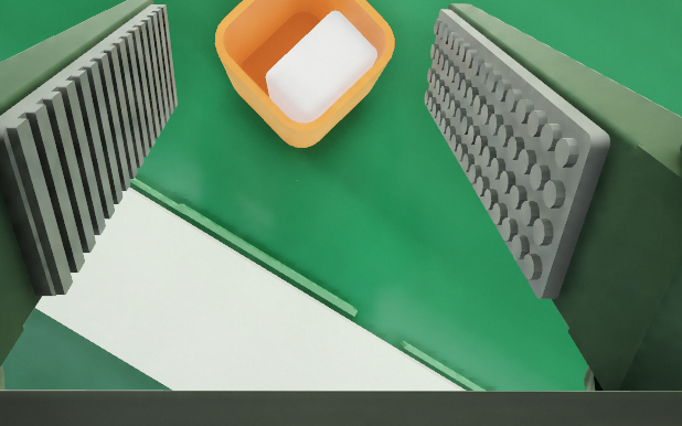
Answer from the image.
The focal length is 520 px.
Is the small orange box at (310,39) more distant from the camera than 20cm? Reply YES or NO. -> NO
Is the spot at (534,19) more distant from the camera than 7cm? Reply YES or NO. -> YES
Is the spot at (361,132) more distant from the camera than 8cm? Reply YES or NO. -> YES
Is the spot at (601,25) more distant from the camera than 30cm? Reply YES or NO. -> NO
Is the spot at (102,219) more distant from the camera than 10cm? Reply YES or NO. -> NO
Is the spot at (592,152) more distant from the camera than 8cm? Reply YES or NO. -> NO
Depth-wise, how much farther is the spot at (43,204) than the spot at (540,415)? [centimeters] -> by 3.1cm
